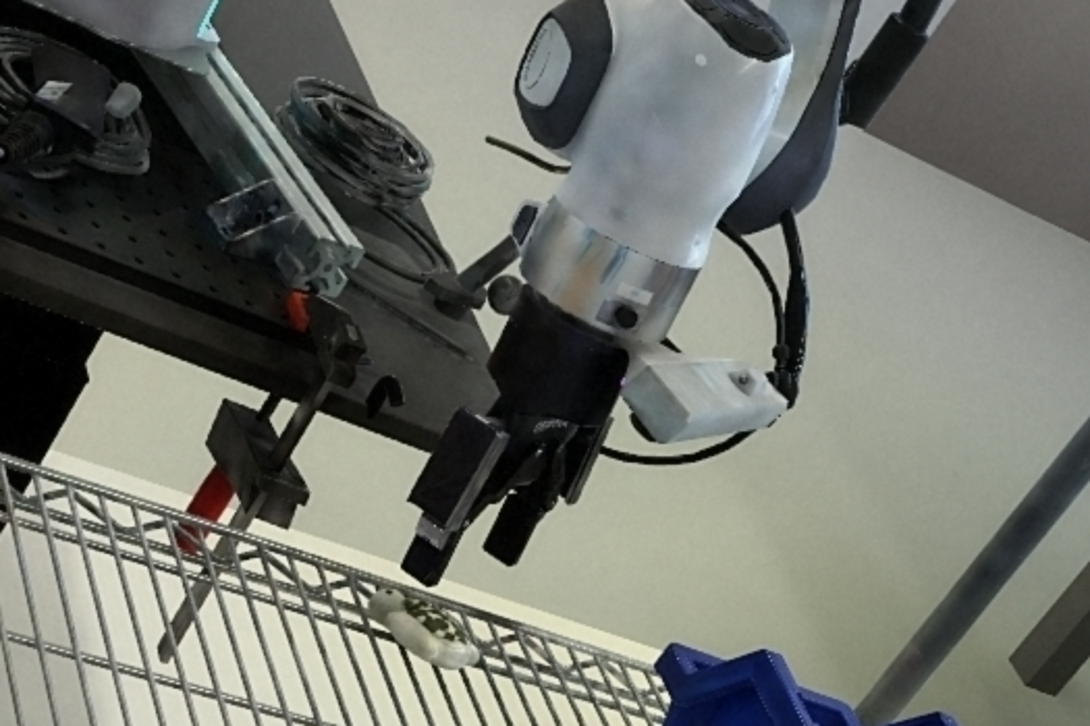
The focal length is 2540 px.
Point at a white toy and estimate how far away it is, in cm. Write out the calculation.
Position in the image: (445, 637)
Edges: (369, 597), (476, 661)
Size in pixels = sqrt((476 - 369)^2 + (661 - 597)^2) = 125 px
Physical size ≈ 7.1 cm
Distance = focal length * physical size / size in pixels = 2540 * 7.1 / 125 = 144.3 cm
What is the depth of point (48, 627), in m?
2.584
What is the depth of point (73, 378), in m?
1.599
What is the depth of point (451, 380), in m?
1.673
